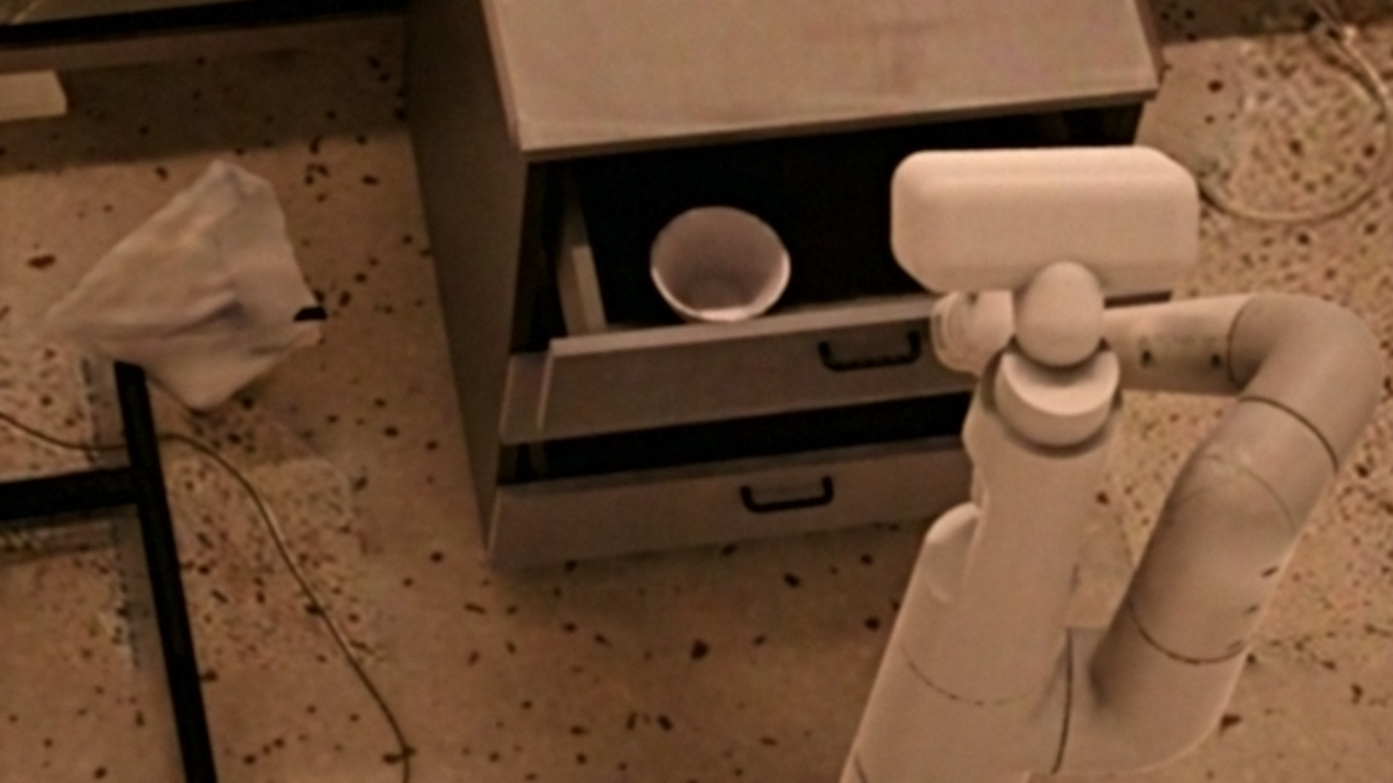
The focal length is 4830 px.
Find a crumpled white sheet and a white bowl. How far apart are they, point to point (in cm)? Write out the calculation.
Crumpled white sheet: pixel (147, 298), depth ≈ 498.6 cm
White bowl: pixel (711, 250), depth ≈ 456.5 cm
Difference across the image ≈ 60.0 cm
Depth difference = 498.6 - 456.5 = 42.1 cm
Straight-line distance = √(difference across the image² + depth difference²) = √(60.0² + 42.1²) = 73.3 cm
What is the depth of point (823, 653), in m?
5.019
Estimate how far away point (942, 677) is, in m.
4.055
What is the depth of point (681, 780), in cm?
491.5
